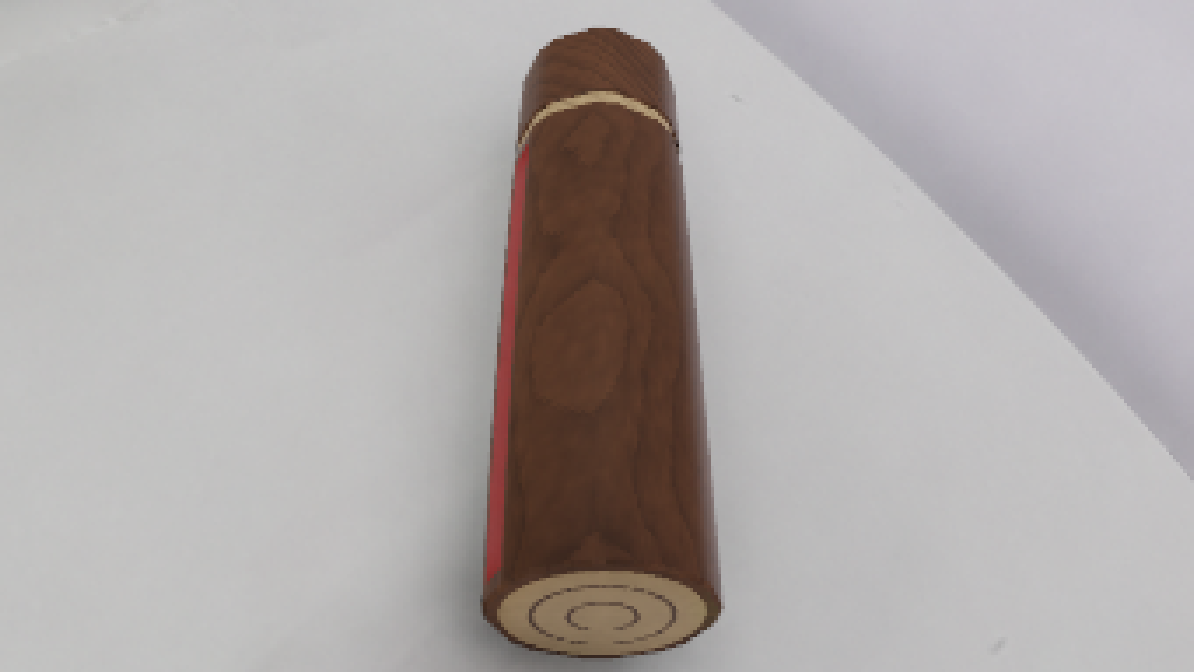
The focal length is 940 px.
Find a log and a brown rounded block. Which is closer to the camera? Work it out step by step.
Log: pixel (614, 439), depth: about 16.9 cm
Brown rounded block: pixel (589, 64), depth: about 23.8 cm
Depths: 16.9 < 23.8
Closer: log
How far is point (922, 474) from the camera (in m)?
0.287
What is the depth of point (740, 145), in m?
0.337
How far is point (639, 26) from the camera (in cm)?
35.0
